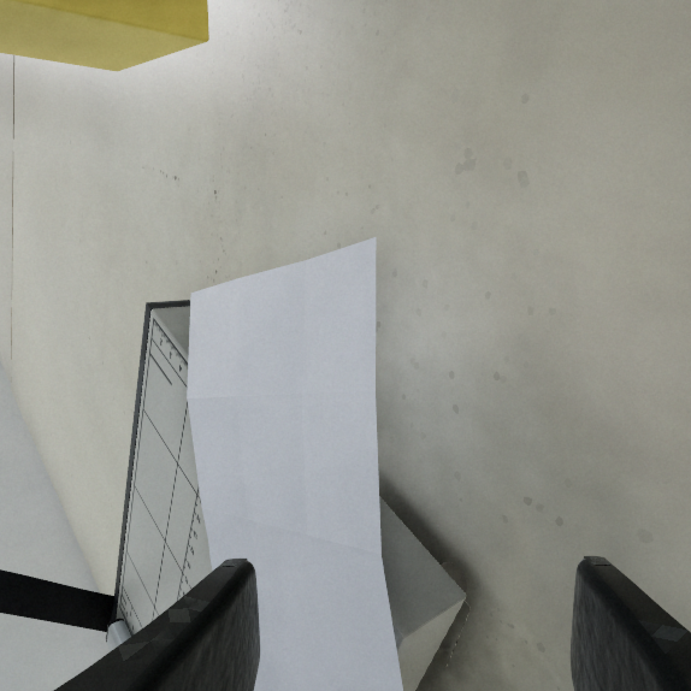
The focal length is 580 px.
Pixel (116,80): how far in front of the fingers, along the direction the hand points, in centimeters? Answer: 27.6 centimeters
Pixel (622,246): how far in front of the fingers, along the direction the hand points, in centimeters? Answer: 5.2 centimeters
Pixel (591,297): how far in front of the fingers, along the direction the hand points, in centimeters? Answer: 5.6 centimeters
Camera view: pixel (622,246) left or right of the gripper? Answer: Right
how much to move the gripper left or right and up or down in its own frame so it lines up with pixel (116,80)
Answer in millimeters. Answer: Left 181 millimeters, then up 146 millimeters
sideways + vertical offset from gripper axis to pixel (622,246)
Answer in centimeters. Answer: Right 4.9 centimeters, then up 6.1 centimeters
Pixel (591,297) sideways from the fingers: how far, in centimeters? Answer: Right 4.4 centimeters
